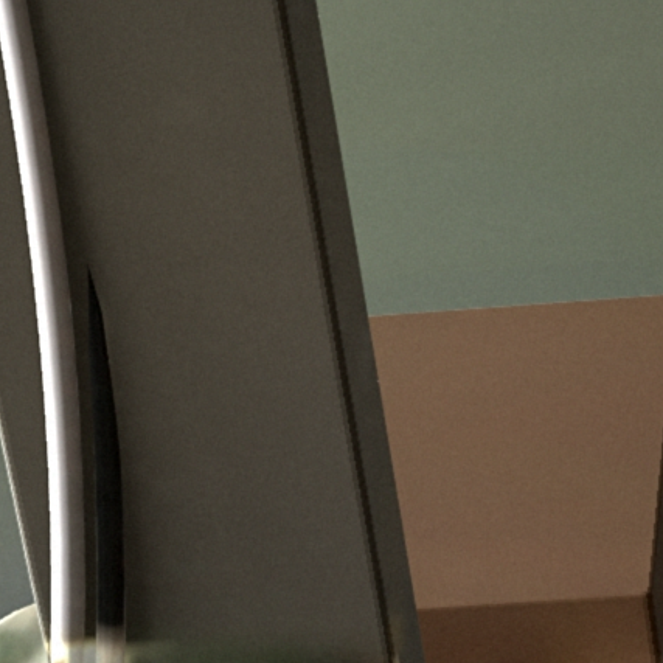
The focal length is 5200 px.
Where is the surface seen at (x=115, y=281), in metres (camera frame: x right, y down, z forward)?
(-0.039, -0.009, 0.937)

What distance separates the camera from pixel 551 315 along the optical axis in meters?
1.149

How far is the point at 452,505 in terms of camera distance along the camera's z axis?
1087 mm

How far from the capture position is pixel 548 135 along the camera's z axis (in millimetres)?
1417

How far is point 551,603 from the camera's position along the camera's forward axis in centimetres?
105.1

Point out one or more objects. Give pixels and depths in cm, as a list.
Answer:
- dark grey metal stand (135,73): 91.4 cm

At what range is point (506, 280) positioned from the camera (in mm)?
1352

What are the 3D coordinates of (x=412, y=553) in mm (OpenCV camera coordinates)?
(17, 46, 1073)

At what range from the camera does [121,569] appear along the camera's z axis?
3.171ft

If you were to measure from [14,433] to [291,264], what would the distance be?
65 mm

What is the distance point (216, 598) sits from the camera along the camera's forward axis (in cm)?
96.9

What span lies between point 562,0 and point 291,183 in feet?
1.879

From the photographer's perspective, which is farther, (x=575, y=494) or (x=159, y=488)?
(x=575, y=494)

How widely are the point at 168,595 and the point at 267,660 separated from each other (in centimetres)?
2.3

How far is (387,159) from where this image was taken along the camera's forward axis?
141.9 cm

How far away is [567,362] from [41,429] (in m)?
0.205
